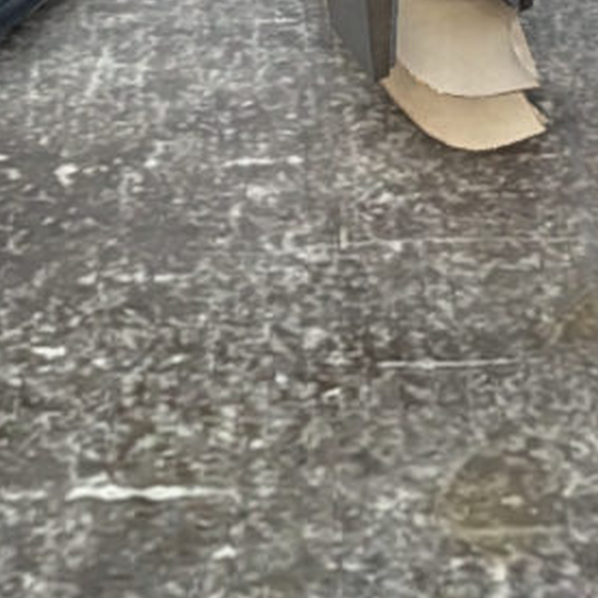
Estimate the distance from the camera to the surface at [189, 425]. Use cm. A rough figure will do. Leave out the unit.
28
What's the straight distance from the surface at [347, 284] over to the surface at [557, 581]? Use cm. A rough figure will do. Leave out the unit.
8
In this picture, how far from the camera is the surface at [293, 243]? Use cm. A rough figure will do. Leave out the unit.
30
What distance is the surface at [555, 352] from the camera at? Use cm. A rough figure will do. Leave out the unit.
28
